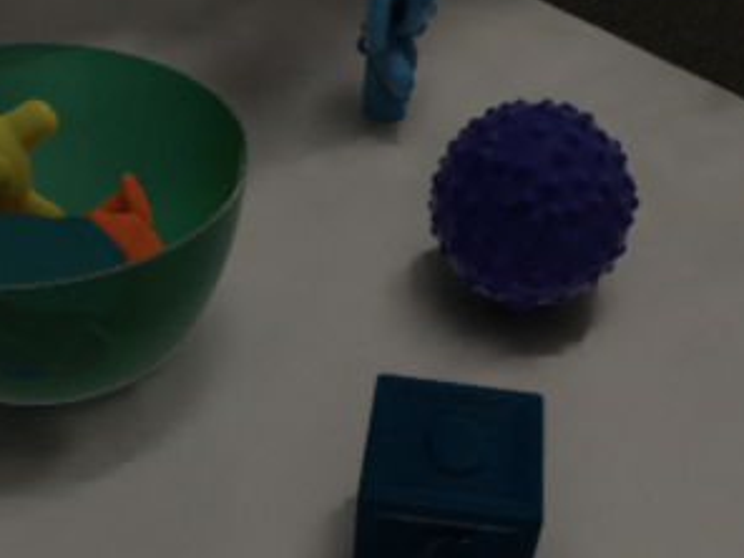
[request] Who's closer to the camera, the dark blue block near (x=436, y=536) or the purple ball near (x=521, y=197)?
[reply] the dark blue block
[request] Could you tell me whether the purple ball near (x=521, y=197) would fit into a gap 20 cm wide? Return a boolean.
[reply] true
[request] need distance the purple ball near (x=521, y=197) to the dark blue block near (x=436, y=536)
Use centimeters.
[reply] approximately 14.7 cm
